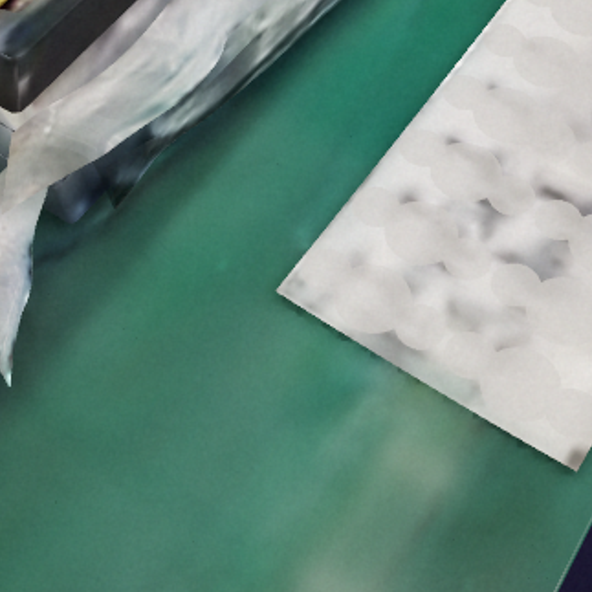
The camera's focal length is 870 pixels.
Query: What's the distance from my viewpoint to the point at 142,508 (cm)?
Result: 37.5 cm.
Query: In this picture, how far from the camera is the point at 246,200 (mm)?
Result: 450 mm.
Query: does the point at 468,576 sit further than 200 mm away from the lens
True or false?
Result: True.
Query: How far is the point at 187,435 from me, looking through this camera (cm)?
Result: 39.0 cm.
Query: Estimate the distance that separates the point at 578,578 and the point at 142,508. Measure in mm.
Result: 839 mm.
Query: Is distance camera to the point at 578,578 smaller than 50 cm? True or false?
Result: False.
